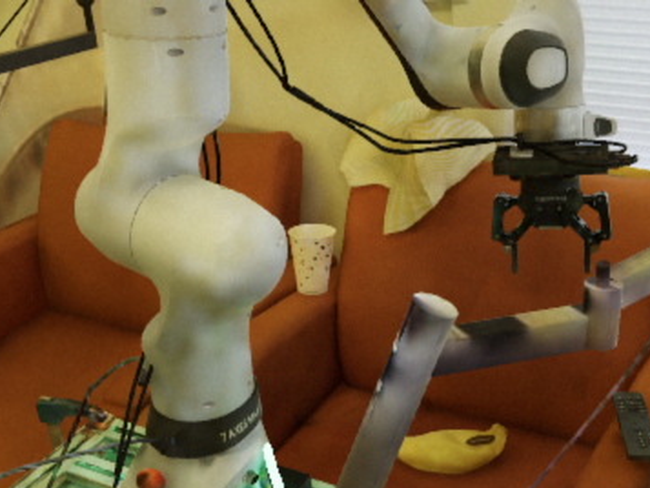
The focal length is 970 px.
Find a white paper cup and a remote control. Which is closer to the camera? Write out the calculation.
White paper cup: at (315, 255), depth: about 175.7 cm
Remote control: at (630, 403), depth: about 140.1 cm
Comparison: 140.1 < 175.7
Closer to the camera: remote control
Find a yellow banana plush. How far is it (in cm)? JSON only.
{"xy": [430, 448], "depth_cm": 160.5}
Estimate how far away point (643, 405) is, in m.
1.396
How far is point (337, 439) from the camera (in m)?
1.698
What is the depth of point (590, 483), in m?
1.254
